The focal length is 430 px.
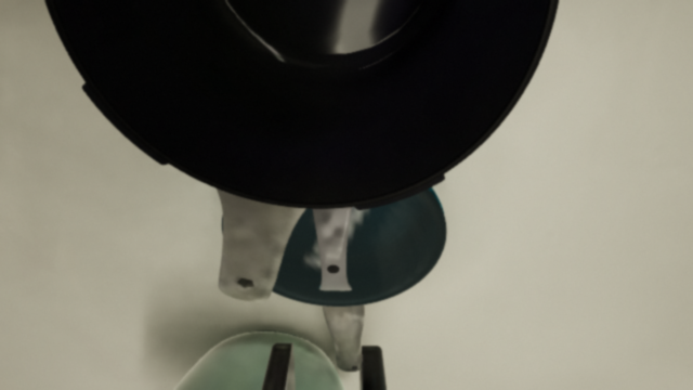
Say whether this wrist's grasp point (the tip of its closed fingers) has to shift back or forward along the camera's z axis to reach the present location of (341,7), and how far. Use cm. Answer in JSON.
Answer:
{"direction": "forward", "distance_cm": 2.2}

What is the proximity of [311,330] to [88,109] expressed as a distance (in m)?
0.213

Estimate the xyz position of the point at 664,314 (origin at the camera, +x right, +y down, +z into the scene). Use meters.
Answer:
(0.230, 0.087, 0.309)

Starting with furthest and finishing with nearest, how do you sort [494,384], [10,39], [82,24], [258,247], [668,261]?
[494,384] → [668,261] → [10,39] → [258,247] → [82,24]

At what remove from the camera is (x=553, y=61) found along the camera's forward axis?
187 mm

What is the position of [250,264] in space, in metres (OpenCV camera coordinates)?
(-0.038, 0.028, 0.170)

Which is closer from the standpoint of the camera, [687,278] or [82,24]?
[82,24]

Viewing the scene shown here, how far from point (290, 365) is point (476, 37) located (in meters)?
0.119

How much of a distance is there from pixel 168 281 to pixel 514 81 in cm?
26.0

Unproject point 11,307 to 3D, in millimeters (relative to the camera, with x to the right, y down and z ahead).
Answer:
(-244, 82, 311)

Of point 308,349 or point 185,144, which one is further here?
point 308,349

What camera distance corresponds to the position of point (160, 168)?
228 millimetres

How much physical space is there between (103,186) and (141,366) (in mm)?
204

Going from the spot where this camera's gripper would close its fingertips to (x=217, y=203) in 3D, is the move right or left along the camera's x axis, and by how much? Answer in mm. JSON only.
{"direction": "left", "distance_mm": 67}

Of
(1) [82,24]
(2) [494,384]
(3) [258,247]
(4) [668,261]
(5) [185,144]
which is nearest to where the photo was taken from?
(1) [82,24]

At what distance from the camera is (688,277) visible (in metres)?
0.282

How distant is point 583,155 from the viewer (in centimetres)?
21.9

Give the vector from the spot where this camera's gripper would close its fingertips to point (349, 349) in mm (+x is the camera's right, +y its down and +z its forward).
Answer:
(9, 48, 148)

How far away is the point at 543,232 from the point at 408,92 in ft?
0.483

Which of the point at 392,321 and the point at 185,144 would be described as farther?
the point at 392,321

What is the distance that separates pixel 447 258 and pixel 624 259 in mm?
112

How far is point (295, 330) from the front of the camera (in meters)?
0.328

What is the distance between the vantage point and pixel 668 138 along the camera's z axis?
212 millimetres

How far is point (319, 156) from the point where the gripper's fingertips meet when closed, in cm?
7.3

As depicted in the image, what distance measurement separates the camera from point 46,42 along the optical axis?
0.184 metres

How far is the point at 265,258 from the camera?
0.547 feet

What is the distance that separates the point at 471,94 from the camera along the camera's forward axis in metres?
0.127
